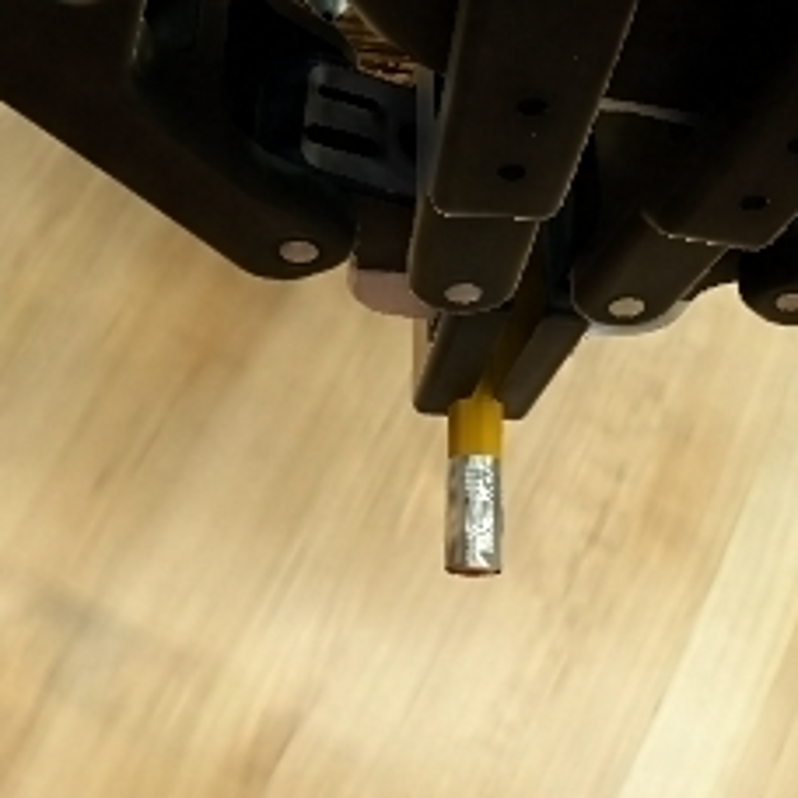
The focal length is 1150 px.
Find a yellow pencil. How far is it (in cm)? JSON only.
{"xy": [467, 418], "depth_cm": 15.4}
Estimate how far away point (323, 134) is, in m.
0.112
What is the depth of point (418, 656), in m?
0.276
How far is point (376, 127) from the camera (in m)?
0.115
